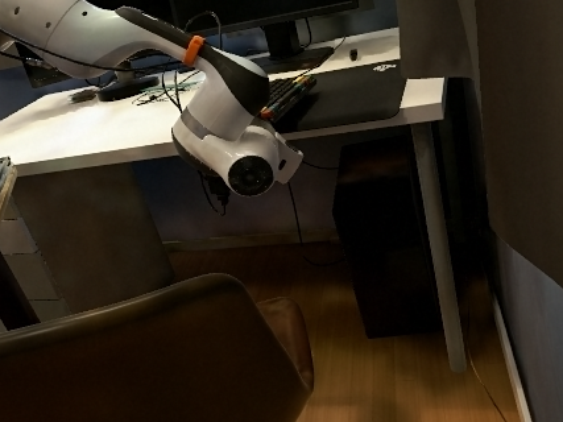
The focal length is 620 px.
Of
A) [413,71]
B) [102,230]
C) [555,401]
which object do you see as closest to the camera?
[413,71]

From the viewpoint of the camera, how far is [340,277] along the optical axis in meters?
2.10

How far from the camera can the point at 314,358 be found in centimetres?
177.1

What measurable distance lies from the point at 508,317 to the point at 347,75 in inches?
29.84

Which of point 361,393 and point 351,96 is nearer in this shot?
point 351,96

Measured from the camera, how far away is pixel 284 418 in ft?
2.82

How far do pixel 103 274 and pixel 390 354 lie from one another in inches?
36.01

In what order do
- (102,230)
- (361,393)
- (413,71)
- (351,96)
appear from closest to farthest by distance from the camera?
(413,71) < (351,96) < (361,393) < (102,230)

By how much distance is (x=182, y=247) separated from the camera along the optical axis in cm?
253.7

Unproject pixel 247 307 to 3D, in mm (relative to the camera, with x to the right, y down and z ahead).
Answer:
(-37, 105, 668)

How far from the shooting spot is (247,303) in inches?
26.12

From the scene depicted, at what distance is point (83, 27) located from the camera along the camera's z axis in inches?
34.72

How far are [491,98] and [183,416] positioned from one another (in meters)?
0.49

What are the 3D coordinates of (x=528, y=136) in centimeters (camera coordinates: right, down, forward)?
(16.9, -5.1, 43.1)

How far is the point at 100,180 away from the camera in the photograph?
6.537 feet

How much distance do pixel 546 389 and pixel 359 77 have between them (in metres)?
0.80

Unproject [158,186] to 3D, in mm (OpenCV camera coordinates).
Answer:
(-484, -96, 2433)

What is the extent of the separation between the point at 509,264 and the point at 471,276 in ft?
1.71

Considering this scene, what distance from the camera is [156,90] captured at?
1.93 m

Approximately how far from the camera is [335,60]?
1721 millimetres

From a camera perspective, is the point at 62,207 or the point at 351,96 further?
the point at 62,207

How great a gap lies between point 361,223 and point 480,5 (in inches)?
45.45
